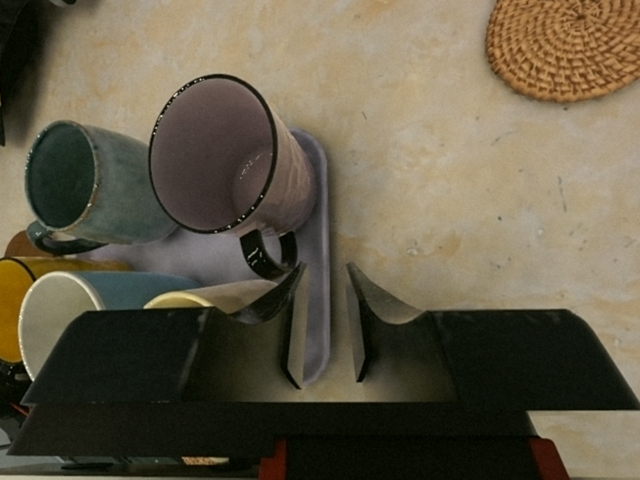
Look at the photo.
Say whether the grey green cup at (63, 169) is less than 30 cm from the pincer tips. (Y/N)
Y
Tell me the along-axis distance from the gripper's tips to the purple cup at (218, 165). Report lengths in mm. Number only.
98
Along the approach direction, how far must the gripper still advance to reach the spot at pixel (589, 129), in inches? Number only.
3.3
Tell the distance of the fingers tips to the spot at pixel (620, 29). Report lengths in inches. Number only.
9.2
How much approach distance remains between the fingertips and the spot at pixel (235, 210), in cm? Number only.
8.2
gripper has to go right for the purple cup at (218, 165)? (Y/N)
N
